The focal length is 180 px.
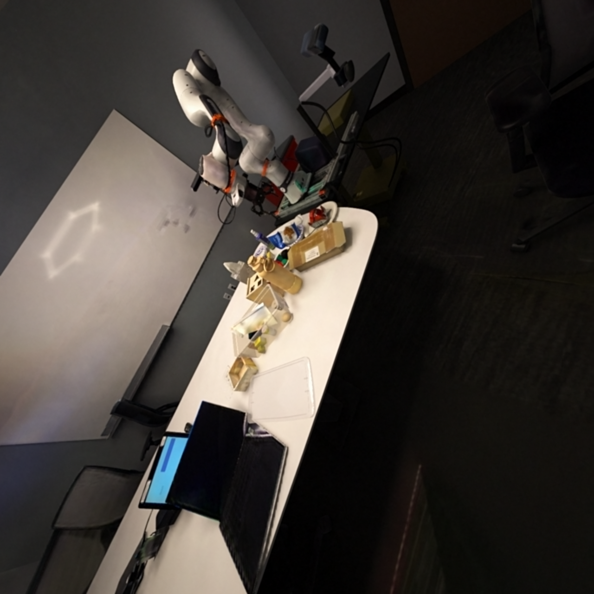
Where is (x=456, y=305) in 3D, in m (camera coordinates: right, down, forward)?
(0.925, 0.050, 1.049)

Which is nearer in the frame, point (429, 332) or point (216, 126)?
point (216, 126)

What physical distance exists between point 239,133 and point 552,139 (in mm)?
1272

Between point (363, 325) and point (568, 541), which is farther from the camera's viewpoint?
point (363, 325)

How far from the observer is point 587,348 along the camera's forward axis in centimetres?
70.7

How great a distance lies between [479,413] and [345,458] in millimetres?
785

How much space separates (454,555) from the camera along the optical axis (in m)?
0.73

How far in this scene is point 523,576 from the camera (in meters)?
0.62

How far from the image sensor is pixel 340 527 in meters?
1.02

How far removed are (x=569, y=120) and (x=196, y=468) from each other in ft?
6.10

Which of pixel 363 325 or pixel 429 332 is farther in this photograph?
pixel 363 325

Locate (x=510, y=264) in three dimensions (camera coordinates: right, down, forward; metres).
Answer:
(1.127, -0.173, 0.958)

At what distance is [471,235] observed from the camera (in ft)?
3.73

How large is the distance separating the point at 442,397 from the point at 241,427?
1.00 m

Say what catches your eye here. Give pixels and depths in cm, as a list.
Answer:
- long brown cardboard box (321, 240): 78.5 cm
- chair (571, 47): 57.3 cm
- clear plastic bin lid (272, 387): 72.4 cm
- tan water bottle (278, 275): 78.6 cm
- black laptop (244, 517): 57.7 cm

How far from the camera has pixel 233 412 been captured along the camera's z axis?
760 millimetres

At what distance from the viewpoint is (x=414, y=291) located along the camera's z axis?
1.24 m

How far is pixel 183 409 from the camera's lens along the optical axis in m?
1.28
